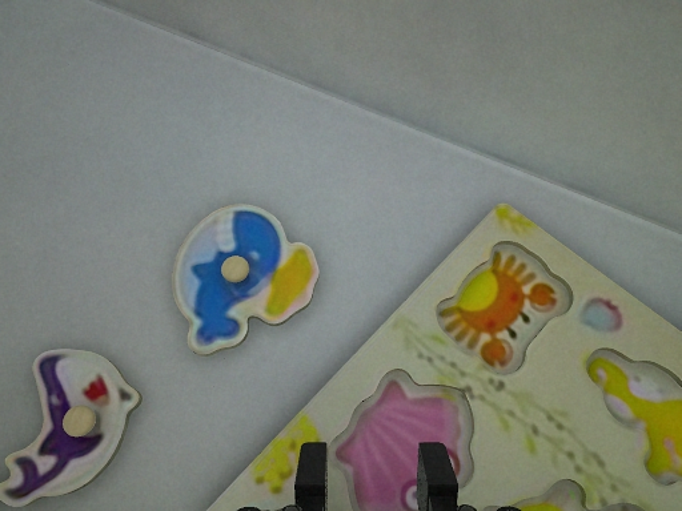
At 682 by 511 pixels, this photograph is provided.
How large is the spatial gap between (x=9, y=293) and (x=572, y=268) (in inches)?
10.41

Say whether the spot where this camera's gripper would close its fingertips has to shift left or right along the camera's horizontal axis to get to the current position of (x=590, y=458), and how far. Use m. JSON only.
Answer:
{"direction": "right", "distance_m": 0.093}

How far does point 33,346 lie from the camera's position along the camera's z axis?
24.4 centimetres

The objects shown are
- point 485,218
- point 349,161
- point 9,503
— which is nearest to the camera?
point 9,503

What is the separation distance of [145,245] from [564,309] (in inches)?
7.93

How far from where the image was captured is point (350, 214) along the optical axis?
271 millimetres

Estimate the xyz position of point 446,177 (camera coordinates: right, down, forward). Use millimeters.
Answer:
(55, -41, 280)

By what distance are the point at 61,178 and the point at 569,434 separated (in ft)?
0.887

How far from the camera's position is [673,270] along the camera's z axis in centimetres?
26.1

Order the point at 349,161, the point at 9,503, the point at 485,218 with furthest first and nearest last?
the point at 349,161 > the point at 485,218 > the point at 9,503

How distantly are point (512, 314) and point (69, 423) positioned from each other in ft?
0.639

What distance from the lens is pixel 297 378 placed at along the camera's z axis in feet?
0.786

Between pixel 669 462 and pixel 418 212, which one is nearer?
pixel 669 462

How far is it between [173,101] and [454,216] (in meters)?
0.165

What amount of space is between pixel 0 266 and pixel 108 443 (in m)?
0.105

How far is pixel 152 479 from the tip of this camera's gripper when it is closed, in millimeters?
118

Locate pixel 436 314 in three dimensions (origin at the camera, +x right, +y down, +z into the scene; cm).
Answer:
(4.4, 2.7, 24.8)

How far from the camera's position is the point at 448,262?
0.254 m

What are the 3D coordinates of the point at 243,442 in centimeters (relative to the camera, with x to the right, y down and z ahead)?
(-4.2, 8.0, 22.9)

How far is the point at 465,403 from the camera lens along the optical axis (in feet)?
0.763

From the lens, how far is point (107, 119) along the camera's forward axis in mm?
293

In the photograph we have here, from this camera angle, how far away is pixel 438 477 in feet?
0.448

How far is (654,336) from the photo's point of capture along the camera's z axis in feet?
0.787

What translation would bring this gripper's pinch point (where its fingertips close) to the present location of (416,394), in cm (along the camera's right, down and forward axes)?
(2.4, -0.1, 8.4)

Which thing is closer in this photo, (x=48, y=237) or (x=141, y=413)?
(x=141, y=413)

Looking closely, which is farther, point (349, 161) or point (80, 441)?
point (349, 161)

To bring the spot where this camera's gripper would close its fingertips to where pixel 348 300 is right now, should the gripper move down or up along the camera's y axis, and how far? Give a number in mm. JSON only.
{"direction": "up", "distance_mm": 40}
